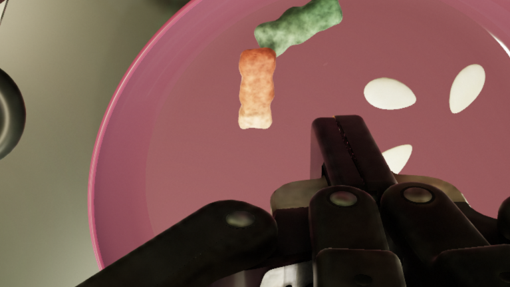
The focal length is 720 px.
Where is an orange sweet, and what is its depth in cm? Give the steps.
Pixel: (255, 82)
Edge pixels: (240, 88), (273, 88)
Span in the image = 273 − 240 = 33 px
Actual span ≈ 1.2 cm
Depth = focal length × actual span ÷ span in the image = 720 × 1.2 ÷ 33 = 26.2 cm
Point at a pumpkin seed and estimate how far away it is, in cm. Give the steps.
Pixel: (391, 97)
Edge pixels: (363, 93), (413, 93)
Span in the image = 413 − 363 = 50 px
Actual span ≈ 1.8 cm
Depth = focal length × actual span ÷ span in the image = 720 × 1.8 ÷ 50 = 25.9 cm
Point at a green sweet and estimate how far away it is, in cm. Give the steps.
Pixel: (307, 19)
Edge pixels: (259, 45), (338, 2)
Span in the image = √((338 − 259)² + (45 − 2)²) = 90 px
Actual span ≈ 3.0 cm
Depth = focal length × actual span ÷ span in the image = 720 × 3.0 ÷ 90 = 24.0 cm
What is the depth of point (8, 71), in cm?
25.3
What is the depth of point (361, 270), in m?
0.097
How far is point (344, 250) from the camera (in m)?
0.101
